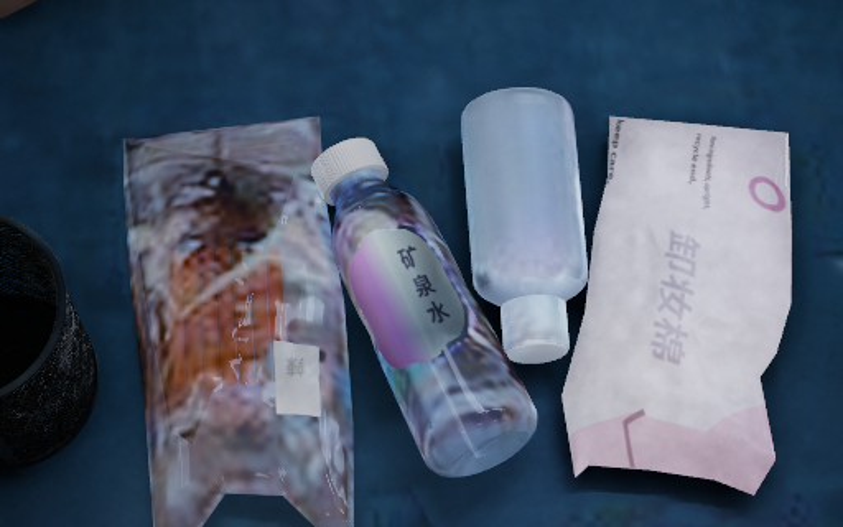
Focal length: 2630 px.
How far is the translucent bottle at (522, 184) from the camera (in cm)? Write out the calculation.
Actual span ≈ 9.8 cm
Endpoints: (515, 87), (531, 294)
Span in the image = √((531 − 515)² + (294 − 87)²) = 208 px
Depth = focal length × actual span ÷ span in the image = 2630 × 9.8 ÷ 208 = 123.9 cm
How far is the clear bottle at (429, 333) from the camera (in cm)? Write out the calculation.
Actual span ≈ 14.7 cm
Endpoints: (350, 174), (495, 465)
Span in the image = √((495 − 350)² + (465 − 174)²) = 325 px
Depth = focal length × actual span ÷ span in the image = 2630 × 14.7 ÷ 325 = 119.0 cm
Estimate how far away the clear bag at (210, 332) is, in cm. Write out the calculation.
Actual span ≈ 9.6 cm
Endpoints: (136, 340), (345, 320)
Span in the image = √((345 − 136)² + (340 − 320)²) = 210 px
Depth = focal length × actual span ÷ span in the image = 2630 × 9.6 ÷ 210 = 120.2 cm
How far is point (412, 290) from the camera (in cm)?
115.4
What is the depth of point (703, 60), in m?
1.243
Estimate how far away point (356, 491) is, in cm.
117.5
